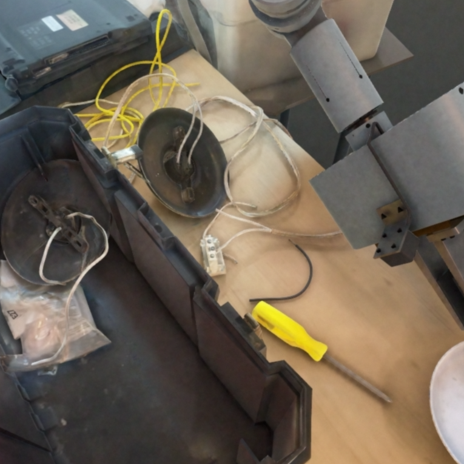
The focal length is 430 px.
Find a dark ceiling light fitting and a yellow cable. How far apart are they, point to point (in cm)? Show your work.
Dark ceiling light fitting: pixel (196, 187), depth ≈ 54.8 cm
Yellow cable: pixel (110, 112), depth ≈ 62.5 cm
Gap across the image ≈ 18.0 cm
Depth gap = 62.5 − 54.8 = 7.7 cm
Straight-line distance = √(gap across the image² + depth gap²) = √(18.0² + 7.7²) = 19.6 cm
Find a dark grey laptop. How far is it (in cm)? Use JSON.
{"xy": [62, 17], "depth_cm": 66.6}
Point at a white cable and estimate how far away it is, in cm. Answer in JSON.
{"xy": [218, 97], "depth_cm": 64.9}
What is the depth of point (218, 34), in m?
0.711
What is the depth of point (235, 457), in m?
0.399
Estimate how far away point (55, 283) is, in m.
0.446
